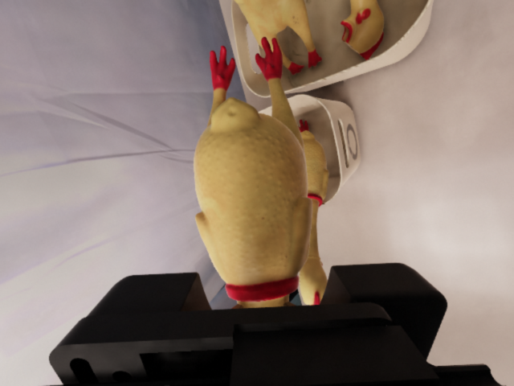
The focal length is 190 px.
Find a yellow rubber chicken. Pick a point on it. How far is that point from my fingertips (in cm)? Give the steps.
Where the fingertips would meet: at (261, 304), depth ≈ 14.2 cm
Yellow rubber chicken: at (249, 153), depth ≈ 10.5 cm
Forward = object depth - fingertip depth = 10.5 - 14.2 = -3.7 cm
Right of the fingertips ≈ -0.8 cm
Down from the fingertips ≈ -10.6 cm
Total distance = √(forward² + right² + down²) = √((-3.7)² + (-0.8)² + (-10.6)²) = 11.3 cm
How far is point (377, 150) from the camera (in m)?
0.359
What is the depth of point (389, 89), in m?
0.317
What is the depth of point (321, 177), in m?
0.295
